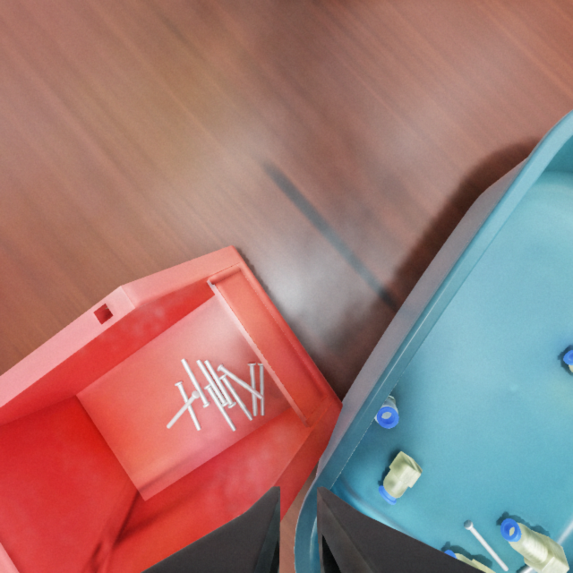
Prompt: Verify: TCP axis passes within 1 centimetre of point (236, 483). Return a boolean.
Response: false

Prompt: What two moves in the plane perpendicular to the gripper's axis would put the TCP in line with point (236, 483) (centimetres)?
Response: left by 2.7 centimetres / down by 1.2 centimetres

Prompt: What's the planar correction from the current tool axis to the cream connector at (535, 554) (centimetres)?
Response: right by 12.1 centimetres / down by 5.6 centimetres

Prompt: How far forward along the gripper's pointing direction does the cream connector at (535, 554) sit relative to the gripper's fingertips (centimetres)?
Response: 5.0 centimetres

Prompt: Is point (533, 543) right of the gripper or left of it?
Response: right

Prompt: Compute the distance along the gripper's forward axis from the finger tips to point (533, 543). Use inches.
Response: 2.0 inches

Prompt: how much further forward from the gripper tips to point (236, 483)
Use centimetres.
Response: 3.5 centimetres

